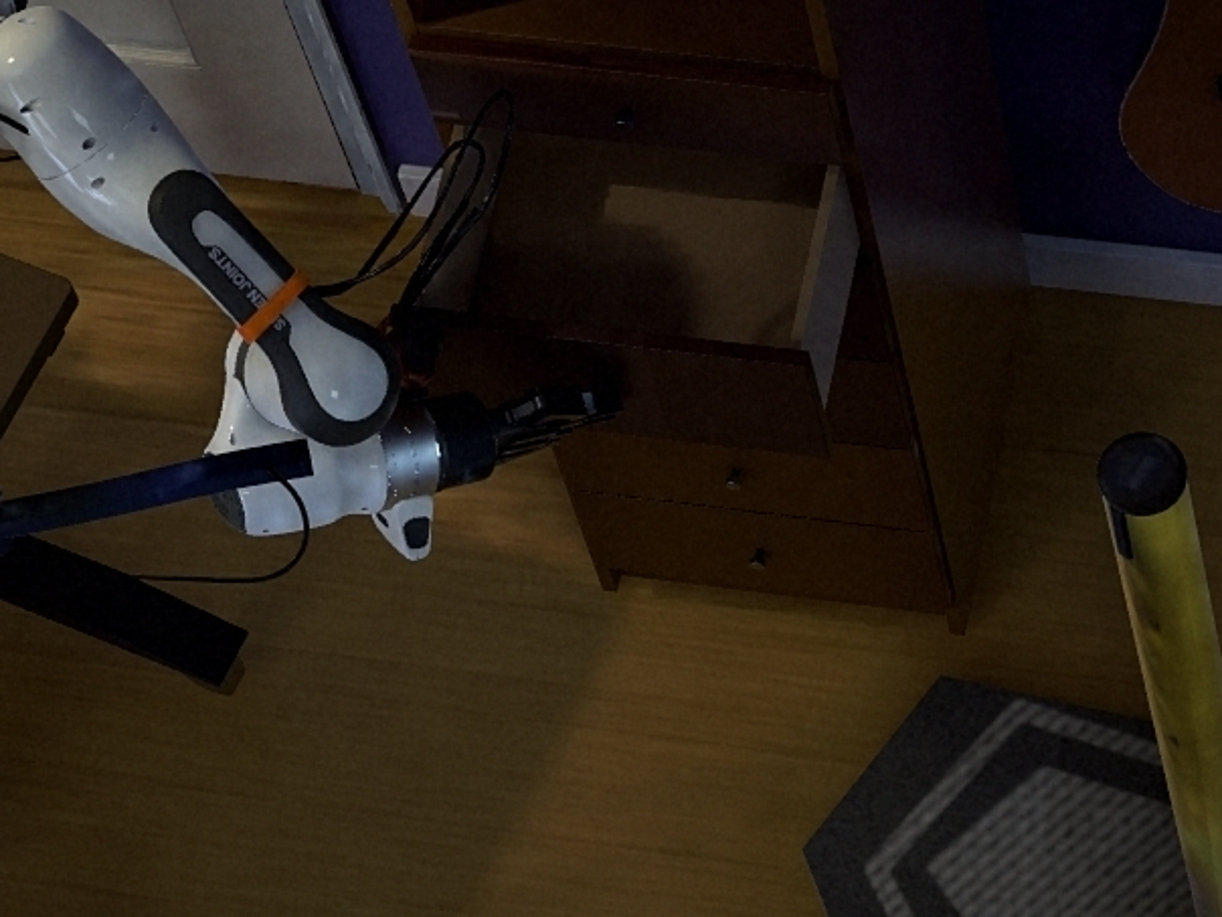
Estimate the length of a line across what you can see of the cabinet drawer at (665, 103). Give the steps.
Actual size ≈ 35.6 cm
Edges: (417, 77), (841, 123)
Apparent size = sqrt((841 - 417)^2 + (123 - 77)^2) = 426 px
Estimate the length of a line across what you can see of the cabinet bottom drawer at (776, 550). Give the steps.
Actual size ≈ 35.6 cm
Edges: (584, 532), (944, 566)
Apparent size = sqrt((944 - 584)^2 + (566 - 532)^2) = 362 px
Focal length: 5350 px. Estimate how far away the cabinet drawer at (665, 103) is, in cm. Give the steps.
Depth = focal length * actual size / apparent size = 5350 * 35.6 / 426 = 447.1 cm
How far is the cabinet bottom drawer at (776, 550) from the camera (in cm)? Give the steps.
Depth = focal length * actual size / apparent size = 5350 * 35.6 / 362 = 526.1 cm
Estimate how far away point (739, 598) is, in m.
5.310
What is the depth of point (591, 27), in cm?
434.0
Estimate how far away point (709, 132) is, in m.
4.391
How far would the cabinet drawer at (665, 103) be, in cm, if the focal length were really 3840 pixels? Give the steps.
Depth = focal length * actual size / apparent size = 3840 * 35.6 / 426 = 320.9 cm
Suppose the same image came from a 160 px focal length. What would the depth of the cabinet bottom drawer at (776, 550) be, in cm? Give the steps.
Depth = focal length * actual size / apparent size = 160 * 35.6 / 362 = 15.7 cm
